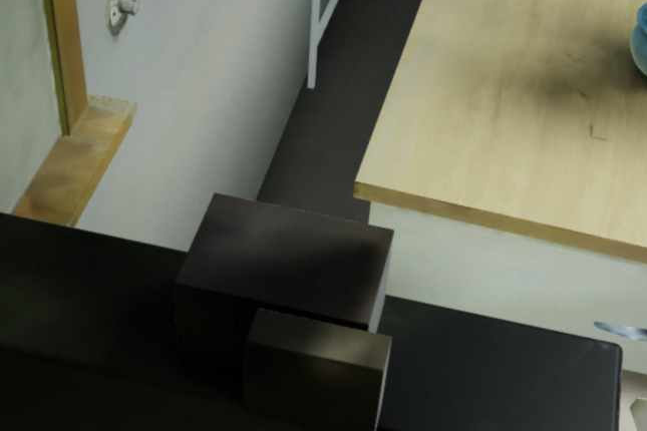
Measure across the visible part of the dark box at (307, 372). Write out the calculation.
True size: about 9.4 cm
Edges: (244, 359), (383, 389)
Apparent size = sqrt((383 - 244)^2 + (389 - 359)^2) = 142 px
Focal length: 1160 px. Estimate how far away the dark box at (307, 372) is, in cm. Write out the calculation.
Depth = focal length * true size / apparent size = 1160 * 9.4 / 142 = 76.8 cm
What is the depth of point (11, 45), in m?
1.11
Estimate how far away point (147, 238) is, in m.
1.77
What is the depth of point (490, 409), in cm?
83.5
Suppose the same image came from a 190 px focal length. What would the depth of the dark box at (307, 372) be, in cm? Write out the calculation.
Depth = focal length * true size / apparent size = 190 * 9.4 / 142 = 12.6 cm
